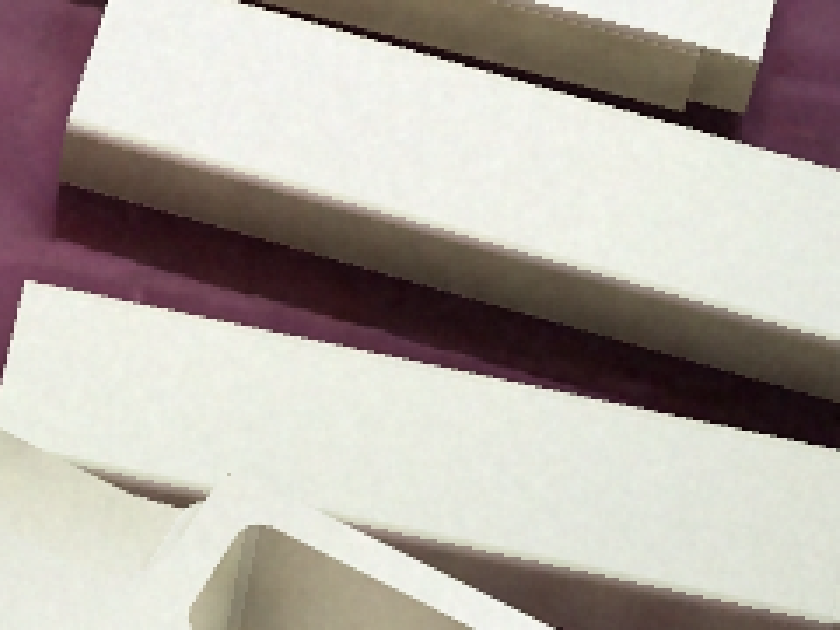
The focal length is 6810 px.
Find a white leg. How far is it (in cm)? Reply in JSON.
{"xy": [624, 267], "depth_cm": 122.6}
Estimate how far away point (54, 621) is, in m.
0.714
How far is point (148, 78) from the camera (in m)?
1.241
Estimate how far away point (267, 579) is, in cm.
73.2
